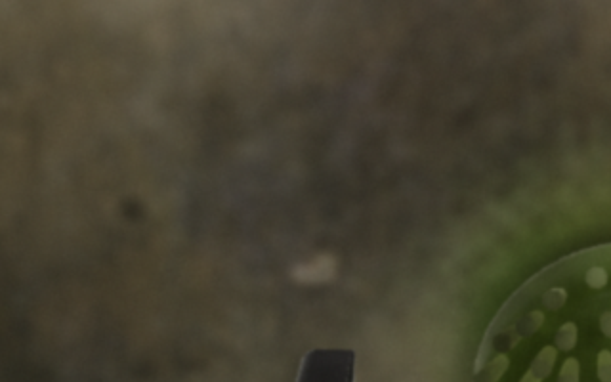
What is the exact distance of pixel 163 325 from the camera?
196mm

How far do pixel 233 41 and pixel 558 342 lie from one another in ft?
0.234

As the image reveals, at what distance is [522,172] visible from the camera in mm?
181

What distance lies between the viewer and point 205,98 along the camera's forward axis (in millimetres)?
182

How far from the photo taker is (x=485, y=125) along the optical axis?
17.9 centimetres

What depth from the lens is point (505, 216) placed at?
0.183m

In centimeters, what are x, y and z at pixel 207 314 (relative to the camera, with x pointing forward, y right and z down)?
(19.4, -1.7, 2.2)

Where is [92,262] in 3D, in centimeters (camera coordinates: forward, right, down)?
(19.3, -3.7, 1.3)

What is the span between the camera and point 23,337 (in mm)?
199

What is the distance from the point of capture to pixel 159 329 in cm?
19.6

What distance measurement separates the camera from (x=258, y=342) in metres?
0.195

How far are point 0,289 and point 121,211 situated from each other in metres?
0.027

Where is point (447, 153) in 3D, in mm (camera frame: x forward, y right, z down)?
(181, 24, -6)

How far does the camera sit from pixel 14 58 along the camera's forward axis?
183 mm
